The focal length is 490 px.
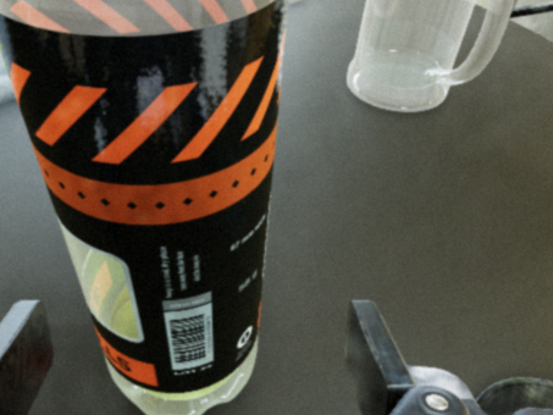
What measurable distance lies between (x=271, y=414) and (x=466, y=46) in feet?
1.526

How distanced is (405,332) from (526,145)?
0.751ft

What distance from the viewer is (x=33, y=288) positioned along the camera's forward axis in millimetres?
281

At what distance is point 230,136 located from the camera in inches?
4.72

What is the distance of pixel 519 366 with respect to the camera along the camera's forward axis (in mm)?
273

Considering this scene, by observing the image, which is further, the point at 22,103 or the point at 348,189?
the point at 348,189

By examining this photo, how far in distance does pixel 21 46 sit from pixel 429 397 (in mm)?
110

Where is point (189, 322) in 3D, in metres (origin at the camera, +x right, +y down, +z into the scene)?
(-0.030, 0.040, 0.163)

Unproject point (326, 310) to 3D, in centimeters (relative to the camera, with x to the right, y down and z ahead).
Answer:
(2.8, 6.1, 28.8)

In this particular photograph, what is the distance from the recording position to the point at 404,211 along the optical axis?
1.168 feet

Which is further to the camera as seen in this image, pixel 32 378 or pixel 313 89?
pixel 313 89

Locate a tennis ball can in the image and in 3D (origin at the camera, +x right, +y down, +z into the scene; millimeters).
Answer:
(147, 195), at (-33, -3, 121)

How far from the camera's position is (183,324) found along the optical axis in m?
0.163

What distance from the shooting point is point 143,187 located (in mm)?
119

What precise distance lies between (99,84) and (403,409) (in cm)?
8.9

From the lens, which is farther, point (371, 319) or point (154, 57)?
point (371, 319)

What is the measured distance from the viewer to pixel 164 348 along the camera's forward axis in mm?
172

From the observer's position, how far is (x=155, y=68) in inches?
3.89
